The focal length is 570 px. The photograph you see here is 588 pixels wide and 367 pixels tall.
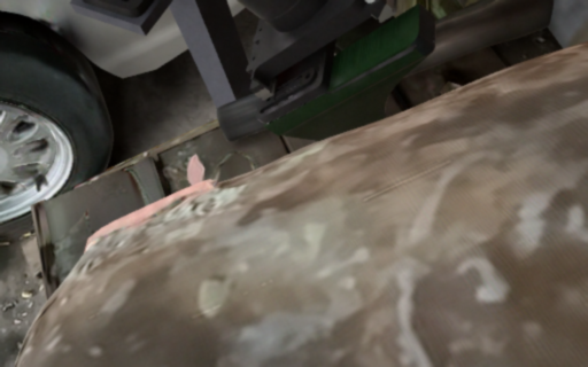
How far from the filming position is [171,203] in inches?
7.55

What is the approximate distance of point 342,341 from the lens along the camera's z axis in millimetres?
136

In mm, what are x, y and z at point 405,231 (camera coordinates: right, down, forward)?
(29, 12, 146)

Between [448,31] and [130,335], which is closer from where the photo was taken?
[130,335]

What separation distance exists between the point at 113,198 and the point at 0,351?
98.2cm

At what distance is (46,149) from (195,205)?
1.13 metres

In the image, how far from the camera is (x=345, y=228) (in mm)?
153

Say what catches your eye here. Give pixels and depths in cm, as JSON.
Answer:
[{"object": "oval pink chip", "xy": [192, 165], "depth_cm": 42.0}]

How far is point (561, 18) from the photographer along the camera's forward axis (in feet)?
1.29

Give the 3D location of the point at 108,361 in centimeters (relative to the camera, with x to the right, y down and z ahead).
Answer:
(-4.7, 4.5, 14.4)

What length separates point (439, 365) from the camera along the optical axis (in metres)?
0.13

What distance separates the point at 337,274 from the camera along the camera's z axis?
14.5cm

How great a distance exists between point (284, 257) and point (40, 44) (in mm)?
1039

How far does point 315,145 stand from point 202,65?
1.684ft

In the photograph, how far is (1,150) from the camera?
1.13 metres

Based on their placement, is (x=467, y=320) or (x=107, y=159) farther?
(x=107, y=159)

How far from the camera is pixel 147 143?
4.573 ft

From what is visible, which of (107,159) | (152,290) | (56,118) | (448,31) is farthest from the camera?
(107,159)
